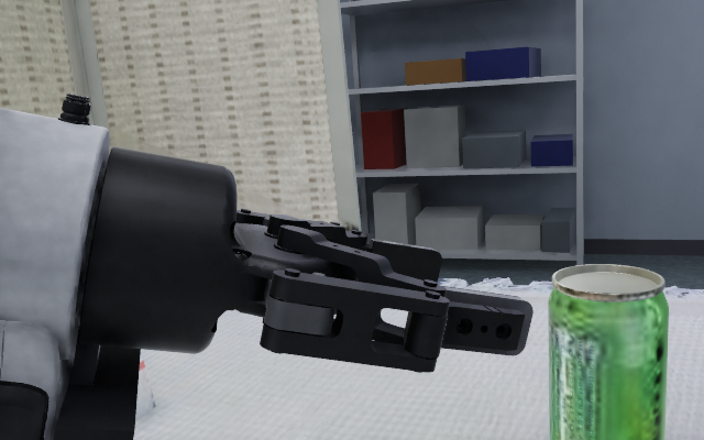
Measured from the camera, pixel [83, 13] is 1092 mm away.
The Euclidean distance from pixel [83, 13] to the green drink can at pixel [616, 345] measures 1023 mm.
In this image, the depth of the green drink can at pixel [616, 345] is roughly 321 mm.
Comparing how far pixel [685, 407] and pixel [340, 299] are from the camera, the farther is pixel [685, 407].
